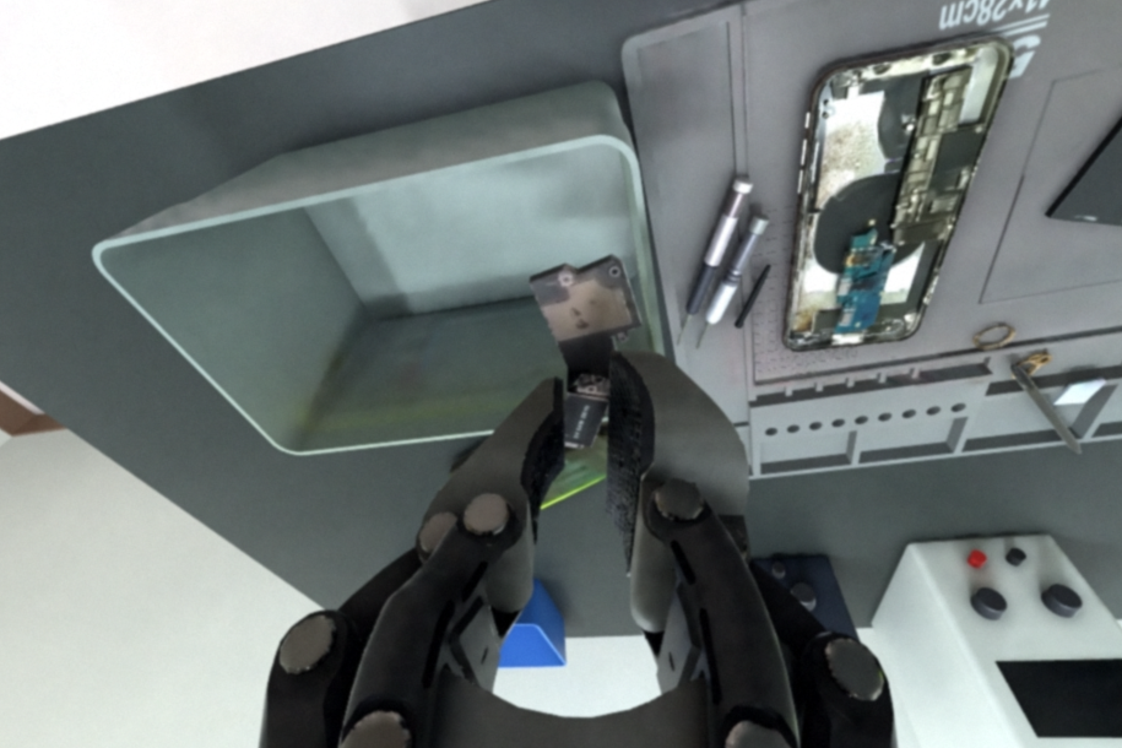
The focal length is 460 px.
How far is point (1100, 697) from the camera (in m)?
0.303
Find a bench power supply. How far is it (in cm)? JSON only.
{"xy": [1009, 638], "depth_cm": 33.6}
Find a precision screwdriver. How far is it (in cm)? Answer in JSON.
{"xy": [724, 293], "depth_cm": 23.0}
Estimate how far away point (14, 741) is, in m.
0.703
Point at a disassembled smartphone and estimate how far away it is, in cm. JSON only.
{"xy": [900, 162], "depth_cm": 19.3}
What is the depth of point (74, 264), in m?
0.250
